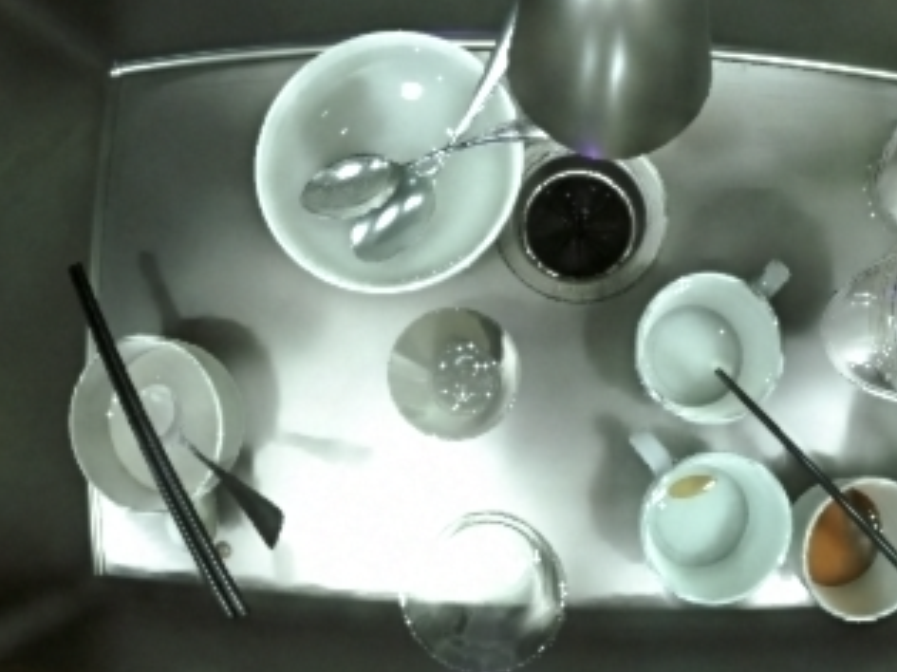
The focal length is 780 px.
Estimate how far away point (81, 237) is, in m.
0.482
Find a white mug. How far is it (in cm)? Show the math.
Pixel: (701, 548)
Edge pixels: (708, 452), (722, 603)
Apparent size = sqrt((722 - 708)^2 + (603 - 452)^2) = 152 px
True size: about 9.2 cm
Distance from the camera = focal length * true size / apparent size = 780 * 9.2 / 152 = 47.2 cm
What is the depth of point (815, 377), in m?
0.511
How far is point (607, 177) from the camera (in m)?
0.548
